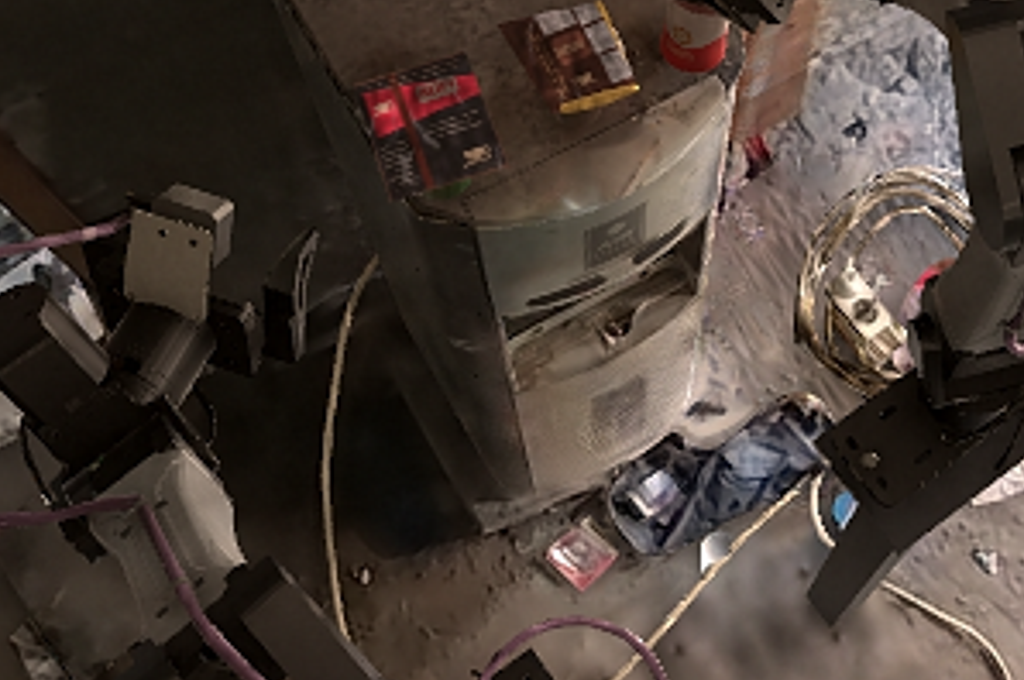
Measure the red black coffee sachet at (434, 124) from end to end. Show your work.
Actual size ≈ 8.8 cm
Opposite edges: (371, 145), (487, 107)
Size in the image = √((487 - 371)² + (145 - 107)²) = 122 px
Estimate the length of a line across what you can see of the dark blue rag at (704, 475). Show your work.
Actual size ≈ 33.7 cm
Opposite edges: (611, 521), (831, 414)
Size in the image = √((831 - 611)² + (521 - 414)²) = 245 px
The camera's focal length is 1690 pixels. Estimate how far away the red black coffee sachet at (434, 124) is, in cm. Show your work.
Depth = focal length · actual size / size in the image = 1690 · 8.8 / 122 = 121.9 cm
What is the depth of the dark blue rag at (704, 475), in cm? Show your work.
Depth = focal length · actual size / size in the image = 1690 · 33.7 / 245 = 232.5 cm
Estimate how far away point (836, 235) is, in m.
2.428
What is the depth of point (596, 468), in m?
2.248
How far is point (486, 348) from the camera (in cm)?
162.7
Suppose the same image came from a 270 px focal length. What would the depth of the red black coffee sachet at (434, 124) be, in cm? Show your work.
Depth = focal length · actual size / size in the image = 270 · 8.8 / 122 = 19.5 cm
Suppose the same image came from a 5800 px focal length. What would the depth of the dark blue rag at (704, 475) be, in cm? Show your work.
Depth = focal length · actual size / size in the image = 5800 · 33.7 / 245 = 797.8 cm
